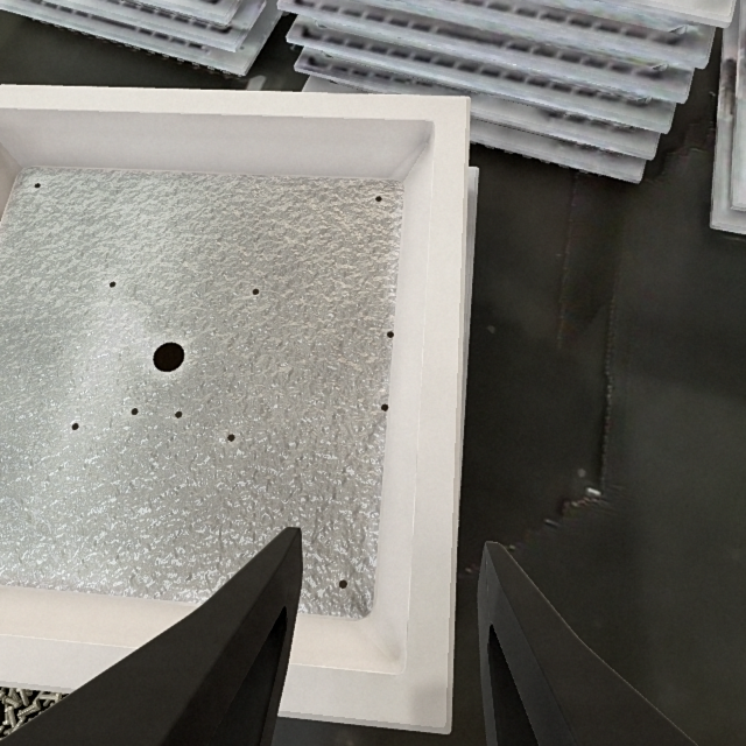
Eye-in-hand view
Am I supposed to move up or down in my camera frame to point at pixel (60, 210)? up
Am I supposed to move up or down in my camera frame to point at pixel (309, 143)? up
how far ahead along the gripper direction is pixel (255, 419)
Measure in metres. ~0.072m
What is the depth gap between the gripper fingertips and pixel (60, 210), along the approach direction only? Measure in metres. ~0.129m
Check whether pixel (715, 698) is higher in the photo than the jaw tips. no
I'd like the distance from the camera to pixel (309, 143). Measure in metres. ~0.208m
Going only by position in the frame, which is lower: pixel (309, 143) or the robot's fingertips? the robot's fingertips
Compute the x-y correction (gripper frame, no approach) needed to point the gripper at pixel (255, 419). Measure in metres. 0.048m to the left and 0.013m down
